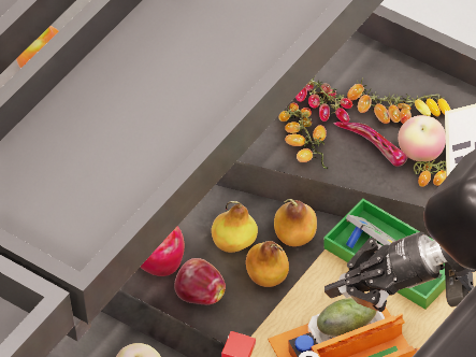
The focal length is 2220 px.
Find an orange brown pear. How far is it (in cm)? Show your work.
Position in the image: (270, 266)
Edge pixels: (257, 244), (277, 284)
Span in pixels = sqrt((277 - 257)^2 + (284 - 244)^2) = 45 px
True span: about 7.7 cm
Distance from the camera = focal length * true span / span in pixels = 2220 * 7.7 / 45 = 379.9 cm
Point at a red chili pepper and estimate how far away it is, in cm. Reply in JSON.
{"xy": [394, 156], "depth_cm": 395.0}
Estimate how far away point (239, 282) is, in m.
3.82
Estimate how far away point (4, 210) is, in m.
3.22
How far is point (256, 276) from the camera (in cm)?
377.5
